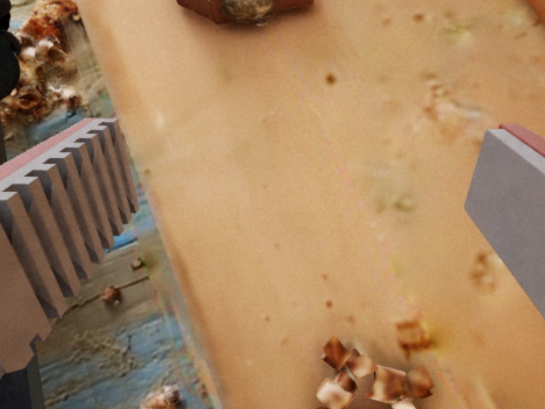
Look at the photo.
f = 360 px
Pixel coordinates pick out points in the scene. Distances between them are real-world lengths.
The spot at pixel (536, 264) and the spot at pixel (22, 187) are 7.2 cm apart.
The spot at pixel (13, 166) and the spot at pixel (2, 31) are 34.2 cm apart.
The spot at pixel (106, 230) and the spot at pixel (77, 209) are 0.9 cm apart.
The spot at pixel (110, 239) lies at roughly 6.9 cm from the camera.
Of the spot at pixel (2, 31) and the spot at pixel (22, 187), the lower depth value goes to the spot at pixel (22, 187).
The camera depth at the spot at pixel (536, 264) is 5.1 cm.
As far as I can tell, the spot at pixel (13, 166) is 5.3 cm from the camera.
